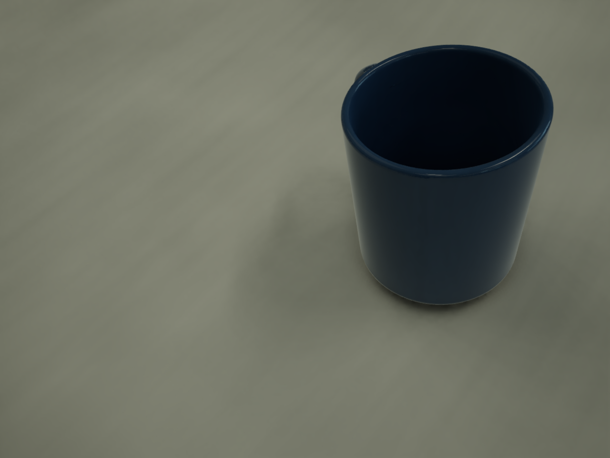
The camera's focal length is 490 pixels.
The mug at pixel [455, 232] length? Round it.
Answer: 12 centimetres.
Can you tell whether the mug at pixel [455, 232] is broader than 4.7 centimetres? Write 1 for yes and 0 for no.
Answer: 1
